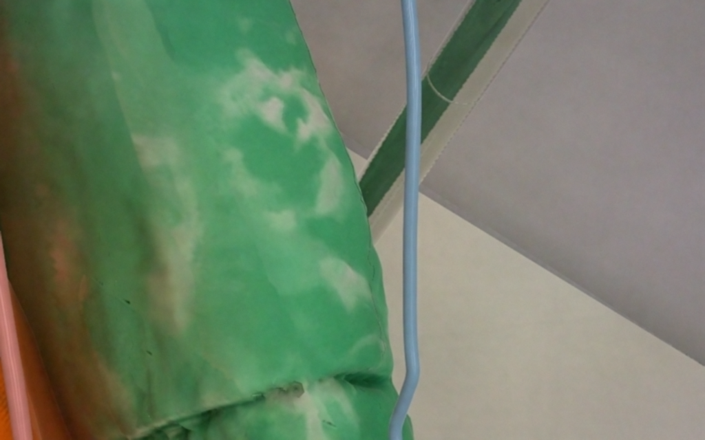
Question: At what distance from the camera does the blue hanger near (x=408, y=344) appear? [centimeters]
Answer: Roughly 37.0 cm.

Question: At what distance from the camera does the surface at (x=67, y=433) appear? [centimeters]
Answer: Roughly 50.5 cm.

Question: At what distance from the camera does the surface at (x=167, y=383) appear? [centimeters]
Answer: Roughly 43.0 cm.

Question: At what distance from the camera does the surface at (x=623, y=413) appear? [centimeters]
Answer: Roughly 78.2 cm.

Question: At what distance from the camera does the surface at (x=502, y=89) appear? [centimeters]
Answer: Roughly 72.5 cm.

Question: At what distance from the camera does the surface at (x=376, y=436) appear? [centimeters]
Answer: Roughly 42.0 cm.

Question: How much further from the camera does the surface at (x=469, y=251) appear to be than the surface at (x=287, y=353)? [centimeters]
Answer: My estimate is 38.4 cm.

Question: How far apart, point to point, are the blue hanger near (x=408, y=344) and the surface at (x=376, y=436)? [centimeters]
Answer: They're about 5.9 cm apart.

